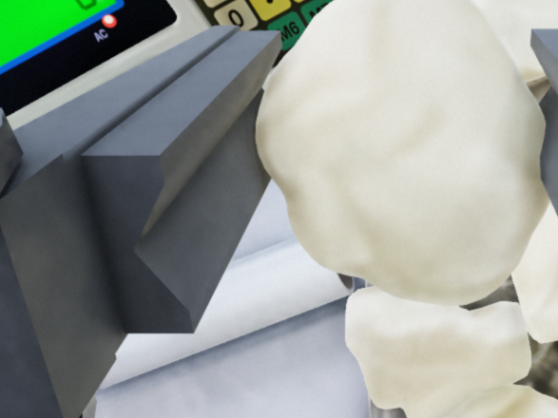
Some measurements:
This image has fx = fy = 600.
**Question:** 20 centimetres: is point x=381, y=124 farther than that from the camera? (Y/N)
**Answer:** N.

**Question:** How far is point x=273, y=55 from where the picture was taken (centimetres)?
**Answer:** I'd estimate 10.1 centimetres.

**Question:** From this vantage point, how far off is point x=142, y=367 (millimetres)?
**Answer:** Roughly 241 millimetres.

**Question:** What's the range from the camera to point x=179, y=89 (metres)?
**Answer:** I'd estimate 0.078 metres.

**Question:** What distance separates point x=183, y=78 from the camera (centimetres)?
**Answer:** Roughly 8.2 centimetres from the viewpoint.

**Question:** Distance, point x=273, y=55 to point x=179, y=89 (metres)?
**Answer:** roughly 0.028 metres

